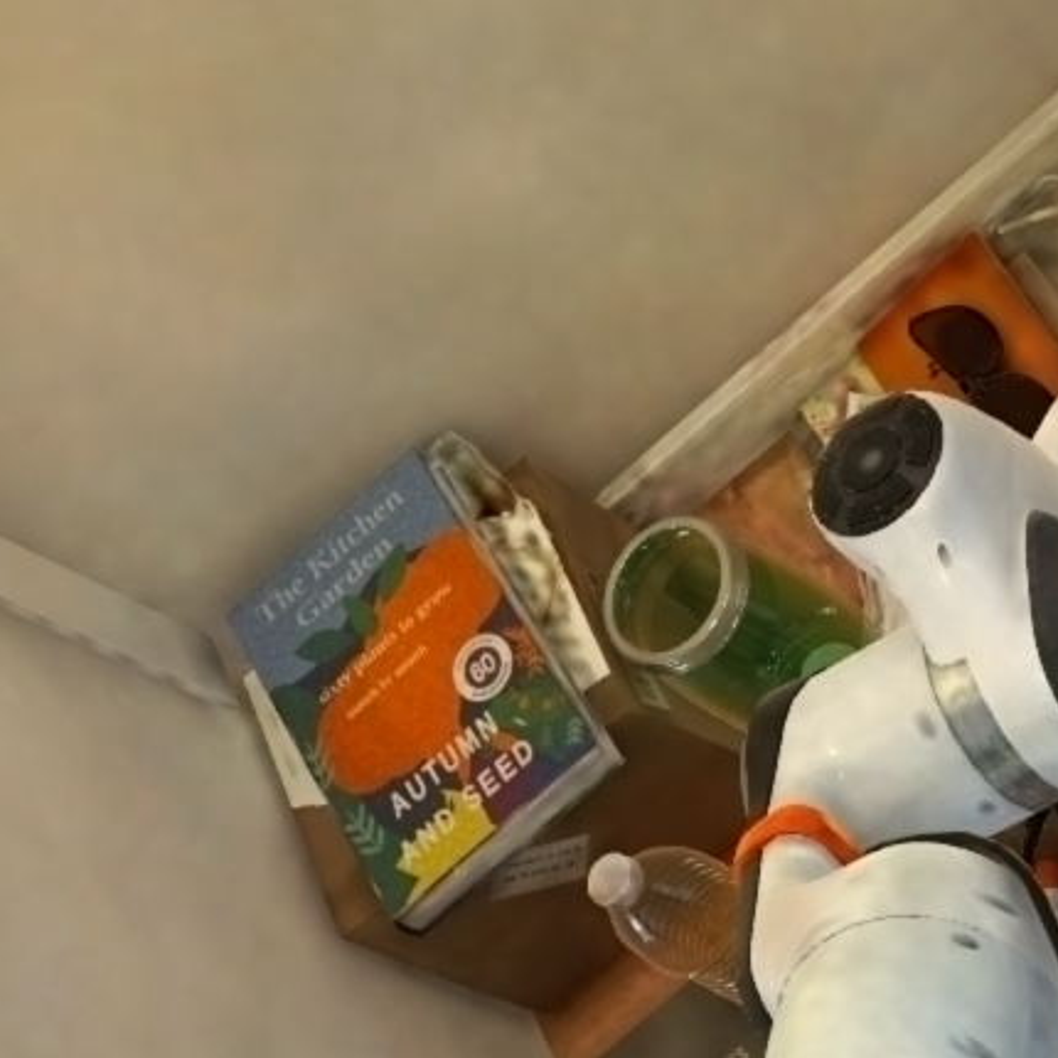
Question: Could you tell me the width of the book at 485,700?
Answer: Close to 15 cm.

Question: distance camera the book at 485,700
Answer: The depth is 196 cm.

